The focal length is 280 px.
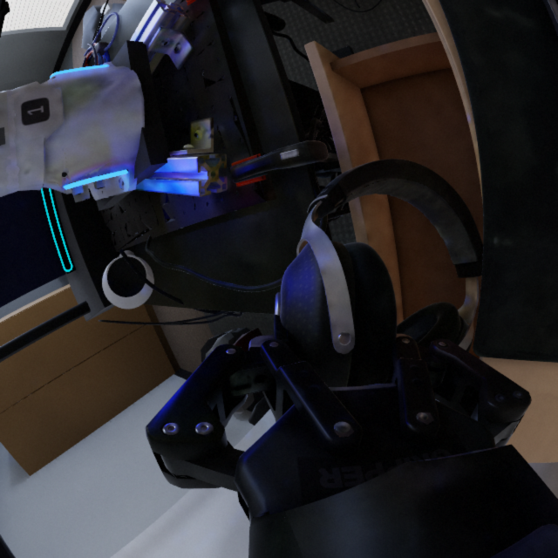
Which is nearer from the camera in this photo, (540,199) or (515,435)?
(540,199)

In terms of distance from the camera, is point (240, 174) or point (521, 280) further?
point (240, 174)

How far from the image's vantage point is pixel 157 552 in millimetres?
372

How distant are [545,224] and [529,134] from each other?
0.059 metres

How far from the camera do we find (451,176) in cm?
26.8

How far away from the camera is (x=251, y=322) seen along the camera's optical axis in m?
1.556

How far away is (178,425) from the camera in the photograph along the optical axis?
6.9 centimetres

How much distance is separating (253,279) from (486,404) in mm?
290

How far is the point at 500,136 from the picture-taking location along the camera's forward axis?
0.385 ft

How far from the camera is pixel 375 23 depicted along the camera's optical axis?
2.005ft

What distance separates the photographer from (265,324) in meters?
1.495

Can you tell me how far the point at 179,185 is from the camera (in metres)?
0.262

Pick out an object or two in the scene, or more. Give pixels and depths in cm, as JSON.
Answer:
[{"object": "black headphones", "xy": [343, 343], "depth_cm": 11.6}]

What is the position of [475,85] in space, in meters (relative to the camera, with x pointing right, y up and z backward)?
(0.124, 0.122, -0.112)

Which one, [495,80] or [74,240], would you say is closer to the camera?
[495,80]

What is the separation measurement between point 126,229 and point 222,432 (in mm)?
504

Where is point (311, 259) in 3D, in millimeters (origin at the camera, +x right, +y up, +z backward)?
(17, 10, -141)

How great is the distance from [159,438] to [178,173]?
276 millimetres
